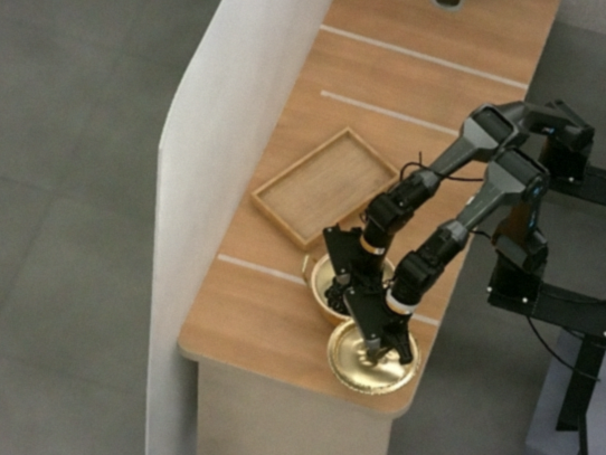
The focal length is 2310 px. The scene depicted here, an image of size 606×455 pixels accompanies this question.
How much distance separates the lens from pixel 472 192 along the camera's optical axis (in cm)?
451.7

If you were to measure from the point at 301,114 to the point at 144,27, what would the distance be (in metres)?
1.16

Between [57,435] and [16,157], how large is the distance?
760mm

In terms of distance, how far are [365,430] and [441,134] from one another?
0.64 m

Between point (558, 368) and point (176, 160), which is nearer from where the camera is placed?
point (176, 160)

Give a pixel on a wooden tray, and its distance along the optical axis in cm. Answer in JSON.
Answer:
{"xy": [329, 199], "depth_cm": 447.9}

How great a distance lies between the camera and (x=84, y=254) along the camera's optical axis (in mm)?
5283

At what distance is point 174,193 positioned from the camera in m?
3.84

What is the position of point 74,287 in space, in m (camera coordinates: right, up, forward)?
(-0.518, -0.137, 5.230)

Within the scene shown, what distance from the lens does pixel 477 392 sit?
16.800ft

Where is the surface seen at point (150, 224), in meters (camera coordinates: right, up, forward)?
(-0.353, 0.008, 5.339)

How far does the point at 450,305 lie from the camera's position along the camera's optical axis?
524.9cm

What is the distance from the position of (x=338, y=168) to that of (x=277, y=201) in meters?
0.14

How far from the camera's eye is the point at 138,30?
5667mm

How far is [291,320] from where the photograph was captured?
14.204 feet

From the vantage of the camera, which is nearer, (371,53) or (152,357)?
(152,357)

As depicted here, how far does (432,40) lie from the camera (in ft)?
15.53

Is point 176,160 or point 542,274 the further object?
point 542,274
